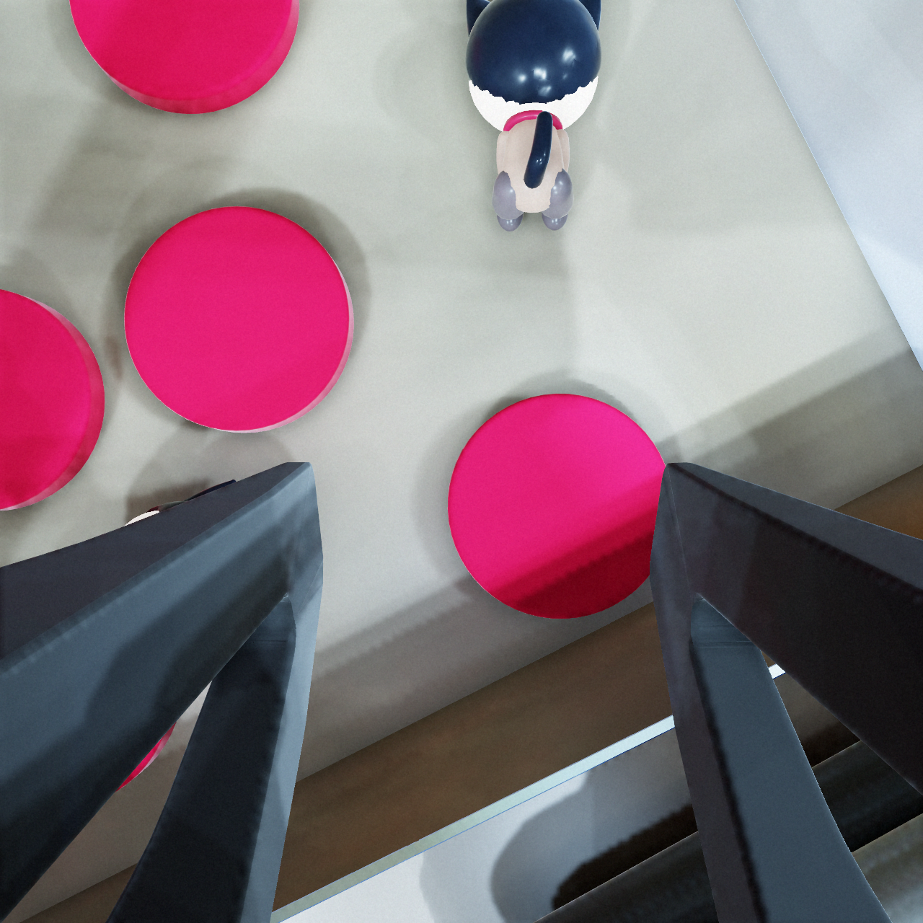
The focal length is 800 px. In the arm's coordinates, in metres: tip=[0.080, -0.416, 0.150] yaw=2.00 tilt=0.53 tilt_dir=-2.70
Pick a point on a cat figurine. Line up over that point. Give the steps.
Cat figurine: at (530, 92)
Where the gripper would land: (476, 493)
Error right in the picture ≈ 0.010 m
Error up in the picture ≈ 0.074 m
Picture right, in the arm's axes = (cos(yaw), sin(yaw)) = (cos(2.00), sin(2.00)) = (-0.416, 0.909)
Picture up, in the arm's axes = (-sin(yaw), cos(yaw)) = (-0.909, -0.416)
Move = error right · picture right + error up · picture up = 0.010 · (-0.416, 0.909) + 0.074 · (-0.909, -0.416) = (-0.071, -0.022) m
Goal = tip + move = (0.080, -0.416) + (-0.071, -0.022) = (0.009, -0.438) m
Length of the move = √((-0.071)² + (-0.022)²) = 0.074 m
Lined up to begin with (within 0.02 m)? 0.074 ≥ 0.02, so no
